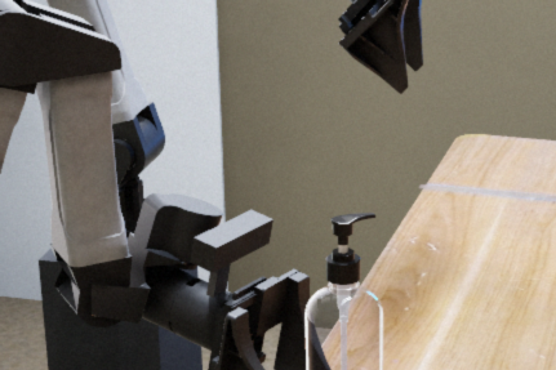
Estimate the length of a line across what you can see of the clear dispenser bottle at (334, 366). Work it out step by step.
Physical size ≈ 6.9 cm
Edge pixels: (305, 366), (382, 366)
Size in the image = 382 - 305 = 77 px
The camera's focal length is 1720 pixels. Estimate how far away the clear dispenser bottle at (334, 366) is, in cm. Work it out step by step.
Depth = focal length * physical size / size in the image = 1720 * 6.9 / 77 = 154.1 cm
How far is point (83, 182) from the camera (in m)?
1.512
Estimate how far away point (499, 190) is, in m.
2.164
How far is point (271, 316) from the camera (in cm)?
159.6
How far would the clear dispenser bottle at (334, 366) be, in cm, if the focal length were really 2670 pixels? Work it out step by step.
Depth = focal length * physical size / size in the image = 2670 * 6.9 / 77 = 239.3 cm
